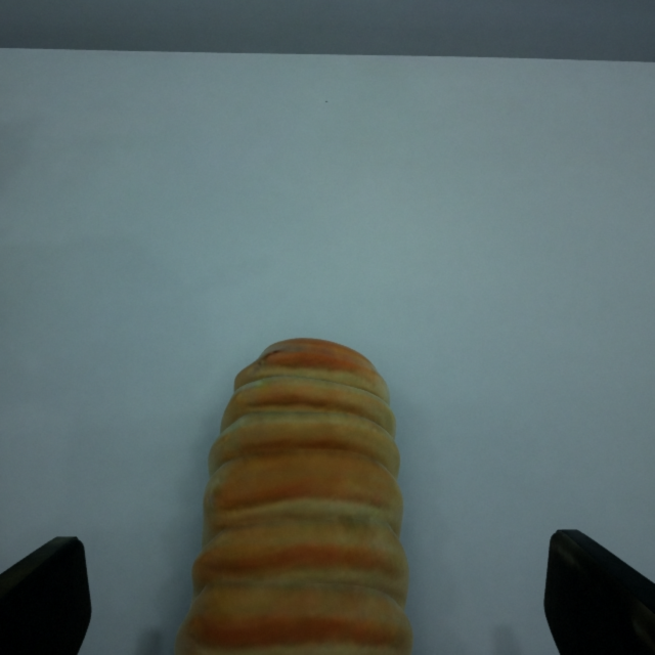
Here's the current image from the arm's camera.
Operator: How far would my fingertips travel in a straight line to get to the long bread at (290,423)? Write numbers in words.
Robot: fifty-nine millimetres
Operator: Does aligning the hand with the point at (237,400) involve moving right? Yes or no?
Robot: no
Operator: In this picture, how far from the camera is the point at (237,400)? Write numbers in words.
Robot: one hundred eighty-eight millimetres
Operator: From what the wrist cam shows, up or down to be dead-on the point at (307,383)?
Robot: up
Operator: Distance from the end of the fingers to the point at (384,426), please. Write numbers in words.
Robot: seventy-seven millimetres
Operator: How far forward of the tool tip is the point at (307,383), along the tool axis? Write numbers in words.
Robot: seventy-two millimetres
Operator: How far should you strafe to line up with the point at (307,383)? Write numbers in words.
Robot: five millimetres left
